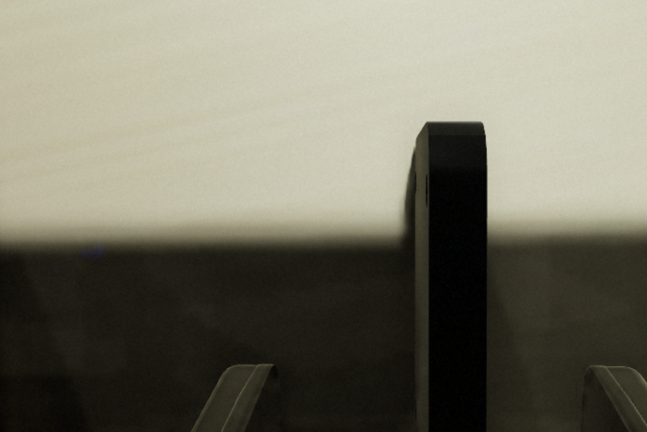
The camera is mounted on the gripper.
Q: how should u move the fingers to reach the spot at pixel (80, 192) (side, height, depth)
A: 2.4 inches to the left, 1.0 inches up, 1.5 inches forward
